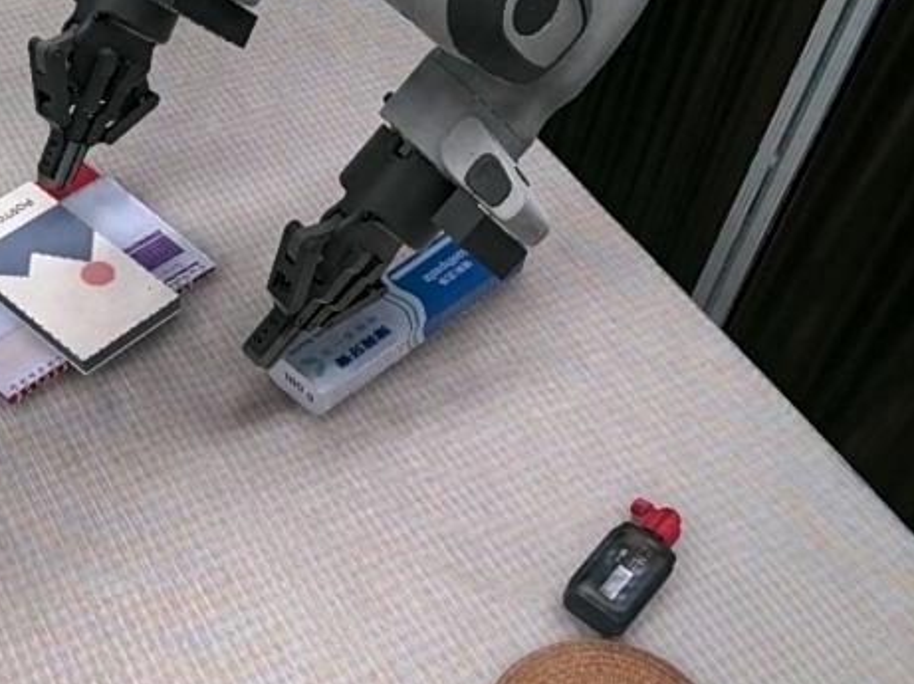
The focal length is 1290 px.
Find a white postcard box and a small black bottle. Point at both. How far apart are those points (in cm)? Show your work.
White postcard box: at (88, 282), depth ≈ 96.5 cm
Small black bottle: at (625, 571), depth ≈ 84.9 cm
Offset across the image ≈ 43.1 cm
Depth offset = 96.5 − 84.9 = 11.6 cm
Distance = √(offset across the image² + depth offset²) = √(43.1² + 11.6²) = 44.6 cm
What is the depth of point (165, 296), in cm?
96.3
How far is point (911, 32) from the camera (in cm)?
123.2
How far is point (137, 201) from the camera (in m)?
1.042
